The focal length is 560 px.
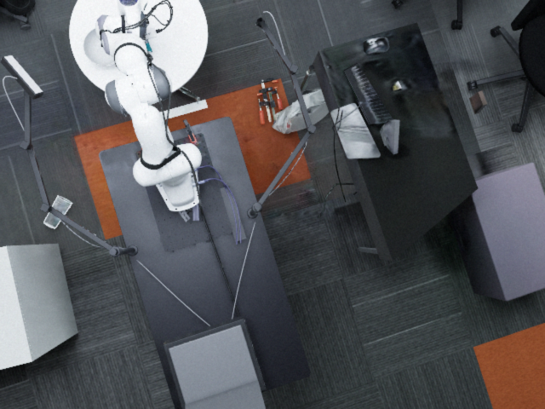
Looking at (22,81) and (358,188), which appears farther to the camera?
(358,188)

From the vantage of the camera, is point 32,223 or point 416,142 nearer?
point 416,142

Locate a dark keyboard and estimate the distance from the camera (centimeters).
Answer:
(370, 111), 249.8 centimeters

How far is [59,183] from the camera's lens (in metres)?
3.136

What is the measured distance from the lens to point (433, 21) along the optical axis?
3.355 m

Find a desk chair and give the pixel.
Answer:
(20, 19)

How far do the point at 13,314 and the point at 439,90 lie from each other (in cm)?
211.0

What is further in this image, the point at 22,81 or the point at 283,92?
the point at 283,92

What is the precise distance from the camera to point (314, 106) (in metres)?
2.944

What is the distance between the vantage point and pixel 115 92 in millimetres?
1795

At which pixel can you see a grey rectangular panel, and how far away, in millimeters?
[221,365], 2299 millimeters

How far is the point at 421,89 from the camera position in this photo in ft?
8.368

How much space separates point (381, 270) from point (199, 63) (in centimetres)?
156.9

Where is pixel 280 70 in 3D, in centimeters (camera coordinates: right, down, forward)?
(4.7, -78.2, 326.8)

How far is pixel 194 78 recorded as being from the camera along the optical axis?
3.229 meters

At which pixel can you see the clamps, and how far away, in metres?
(264, 89), 3.224 metres

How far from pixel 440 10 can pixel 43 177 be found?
251.1 cm

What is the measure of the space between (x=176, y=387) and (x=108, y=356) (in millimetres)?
953

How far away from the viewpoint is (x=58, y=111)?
3161 mm

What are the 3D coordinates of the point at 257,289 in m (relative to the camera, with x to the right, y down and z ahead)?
(-0.065, 0.369, 2.443)

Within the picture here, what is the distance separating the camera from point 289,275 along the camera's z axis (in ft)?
10.480
